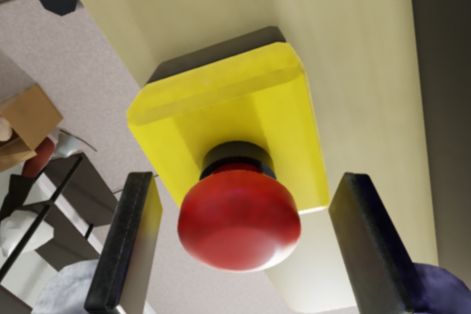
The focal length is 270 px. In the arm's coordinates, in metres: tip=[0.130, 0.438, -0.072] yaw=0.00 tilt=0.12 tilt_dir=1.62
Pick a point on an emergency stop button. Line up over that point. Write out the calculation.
Emergency stop button: pixel (210, 141)
Spot straight below the gripper: (243, 159)
Gap right in the picture ≈ -0.012 m
Gap up in the picture ≈ 0.008 m
Picture right, in the arm's axes = (cos(yaw), sin(yaw)) = (cos(0.00), sin(0.00)) = (1.000, 0.000)
Picture up, in the arm's axes = (-sin(yaw), cos(yaw)) = (0.000, 1.000)
Move = gap right × picture right + gap up × picture up = -0.012 × (1.000, 0.000) + 0.008 × (0.000, 1.000) = (-0.012, 0.008) m
Goal = tip + move = (0.130, 0.438) + (-0.012, 0.008) = (0.118, 0.446) m
Distance to move = √((-0.012)² + 0.008²) = 0.014 m
Lined up already (within 0.02 m)? 0.014 < 0.02, so yes
